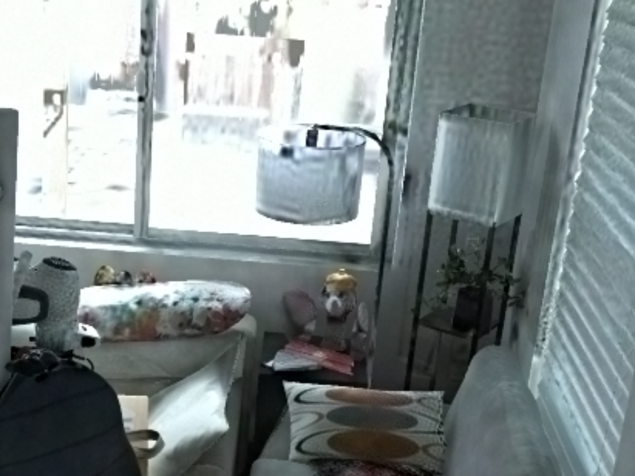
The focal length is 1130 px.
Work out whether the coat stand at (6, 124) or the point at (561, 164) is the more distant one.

the point at (561, 164)

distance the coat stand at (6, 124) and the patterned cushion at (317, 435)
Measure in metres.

about 2.12 m

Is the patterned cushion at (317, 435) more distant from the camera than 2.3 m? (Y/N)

Y

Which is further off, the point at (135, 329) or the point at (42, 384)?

the point at (135, 329)

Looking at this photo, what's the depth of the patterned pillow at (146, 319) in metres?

about 3.61 m

